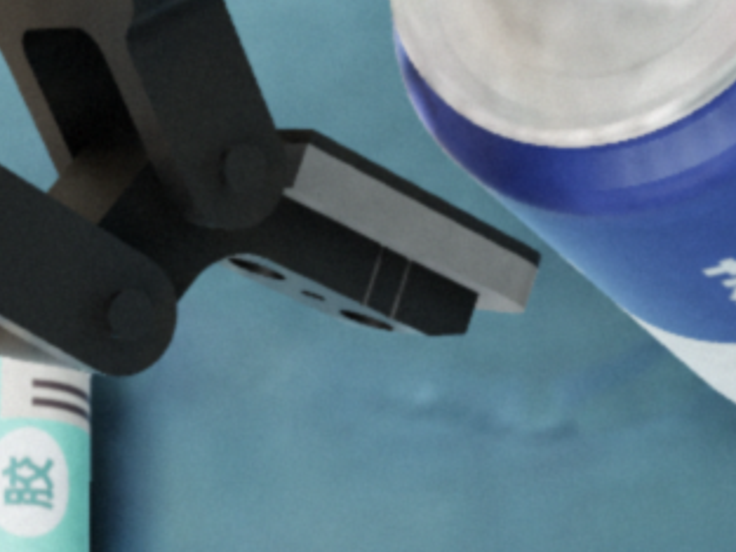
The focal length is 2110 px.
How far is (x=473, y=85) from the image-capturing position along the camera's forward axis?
10.03 inches

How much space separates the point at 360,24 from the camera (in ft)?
1.343

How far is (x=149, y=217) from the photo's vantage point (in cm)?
21.4

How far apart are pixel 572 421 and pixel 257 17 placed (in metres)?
0.111

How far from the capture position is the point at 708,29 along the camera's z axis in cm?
24.0

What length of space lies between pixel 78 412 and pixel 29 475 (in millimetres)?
17

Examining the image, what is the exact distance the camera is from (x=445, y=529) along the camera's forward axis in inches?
14.43

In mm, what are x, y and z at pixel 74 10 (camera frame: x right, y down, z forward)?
(-28, -25, 209)

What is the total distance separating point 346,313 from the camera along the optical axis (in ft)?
0.793

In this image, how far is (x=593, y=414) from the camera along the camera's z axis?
361 millimetres

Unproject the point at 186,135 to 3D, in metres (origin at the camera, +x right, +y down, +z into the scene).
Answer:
(-0.017, -0.014, 0.210)

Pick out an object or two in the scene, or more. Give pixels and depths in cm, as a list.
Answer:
- blue white drink can (657,19): 24.4 cm

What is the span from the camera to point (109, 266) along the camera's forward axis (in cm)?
20.5
